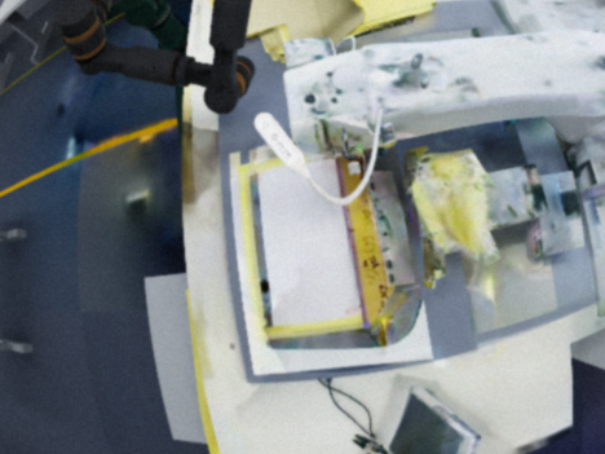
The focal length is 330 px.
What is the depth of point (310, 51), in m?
0.475
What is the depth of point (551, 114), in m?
0.458
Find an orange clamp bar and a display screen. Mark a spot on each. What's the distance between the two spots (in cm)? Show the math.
Orange clamp bar: at (380, 225), depth ≈ 62.3 cm
Display screen: at (416, 445), depth ≈ 43.8 cm
Difference across the image ≈ 37.8 cm
Depth difference = 62.3 - 43.8 = 18.5 cm
Total distance = √(difference across the image² + depth difference²) = √(37.8² + 18.5²) = 42.1 cm
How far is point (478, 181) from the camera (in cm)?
51.4
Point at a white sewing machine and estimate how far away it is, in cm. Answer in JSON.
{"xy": [427, 88], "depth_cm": 41.0}
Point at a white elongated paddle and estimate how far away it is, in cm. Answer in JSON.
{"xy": [295, 157], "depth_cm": 46.2}
